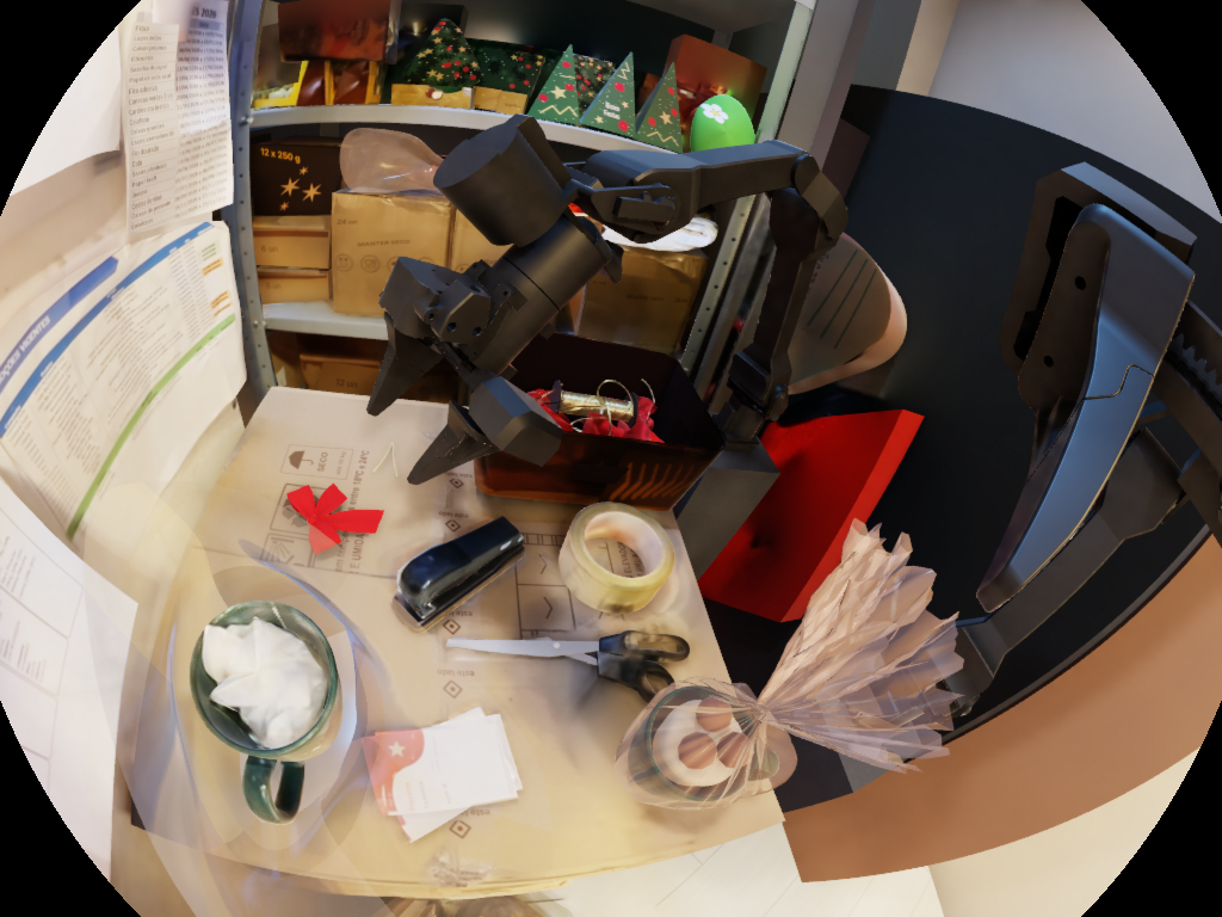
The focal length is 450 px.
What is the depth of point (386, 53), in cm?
46.1
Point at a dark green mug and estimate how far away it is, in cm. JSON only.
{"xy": [257, 774], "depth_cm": 14.1}
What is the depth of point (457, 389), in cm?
106.1
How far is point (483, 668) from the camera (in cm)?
32.7
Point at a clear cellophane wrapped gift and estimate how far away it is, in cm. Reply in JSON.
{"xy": [678, 761], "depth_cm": 21.8}
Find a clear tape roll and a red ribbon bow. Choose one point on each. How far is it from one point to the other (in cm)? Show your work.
Clear tape roll: pixel (648, 537), depth ~ 45.0 cm
Red ribbon bow: pixel (355, 518), depth ~ 37.9 cm
Difference across the image ~ 28.1 cm
Depth difference = 45.0 - 37.9 = 7.1 cm
Distance = sqrt(difference across the image**2 + depth difference**2) = sqrt(28.1**2 + 7.1**2) = 29.0 cm
